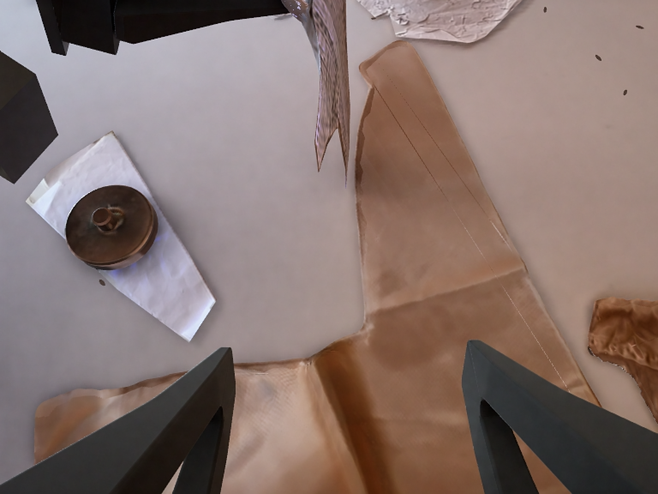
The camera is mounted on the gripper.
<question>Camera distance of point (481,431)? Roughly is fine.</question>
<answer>~11 cm</answer>
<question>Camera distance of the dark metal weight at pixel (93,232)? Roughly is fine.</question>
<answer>~39 cm</answer>
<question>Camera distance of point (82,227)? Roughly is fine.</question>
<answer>~39 cm</answer>
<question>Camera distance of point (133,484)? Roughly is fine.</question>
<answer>~7 cm</answer>
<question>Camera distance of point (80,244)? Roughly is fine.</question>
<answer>~38 cm</answer>
